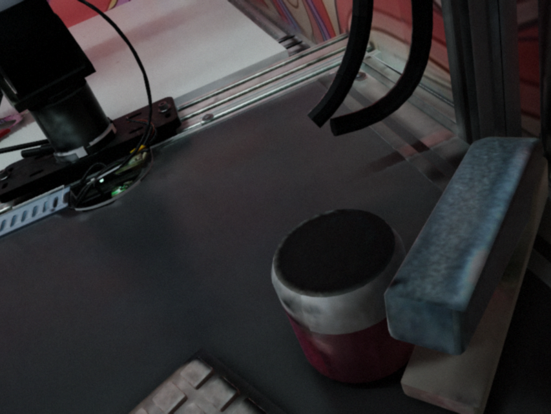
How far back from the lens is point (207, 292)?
31.7 cm
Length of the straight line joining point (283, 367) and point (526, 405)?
10.9 cm
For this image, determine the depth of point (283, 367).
25.7 cm
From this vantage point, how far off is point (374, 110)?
33.5 cm
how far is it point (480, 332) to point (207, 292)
16.1 cm
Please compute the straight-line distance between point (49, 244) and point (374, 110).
28.8 cm
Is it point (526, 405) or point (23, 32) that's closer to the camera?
point (526, 405)
